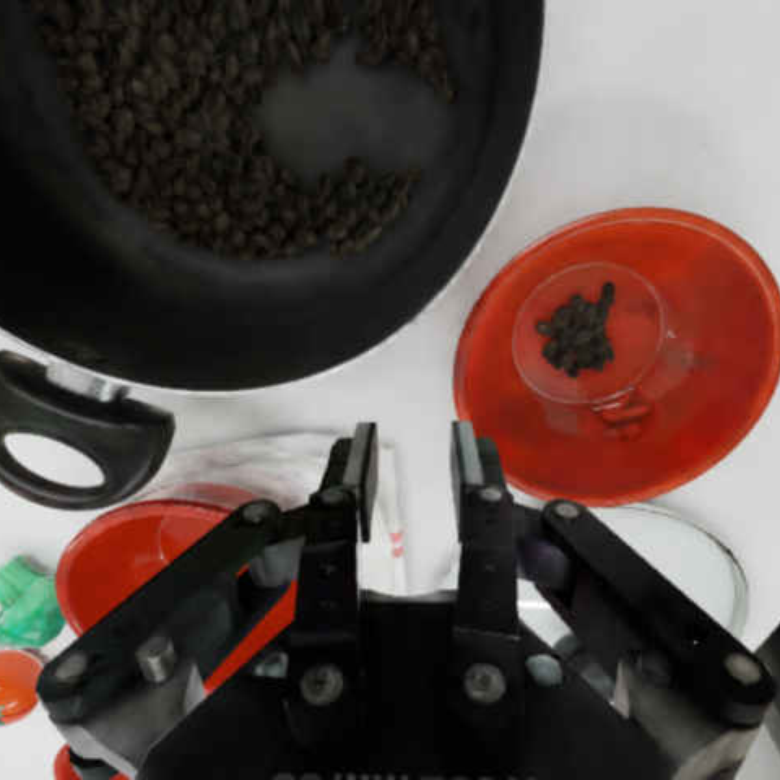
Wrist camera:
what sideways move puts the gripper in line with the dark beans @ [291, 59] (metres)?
0.057 m left

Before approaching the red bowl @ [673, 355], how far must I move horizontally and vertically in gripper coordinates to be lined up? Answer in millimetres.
148 mm right, then 26 mm down

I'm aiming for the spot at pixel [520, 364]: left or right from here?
Right

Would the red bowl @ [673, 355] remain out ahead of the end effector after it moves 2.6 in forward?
Yes

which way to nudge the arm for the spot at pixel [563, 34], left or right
Right

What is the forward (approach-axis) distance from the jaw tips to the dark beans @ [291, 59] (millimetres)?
135 mm

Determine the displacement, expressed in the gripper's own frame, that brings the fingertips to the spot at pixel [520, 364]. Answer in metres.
0.061 m right, then 0.034 m down, then 0.140 m forward

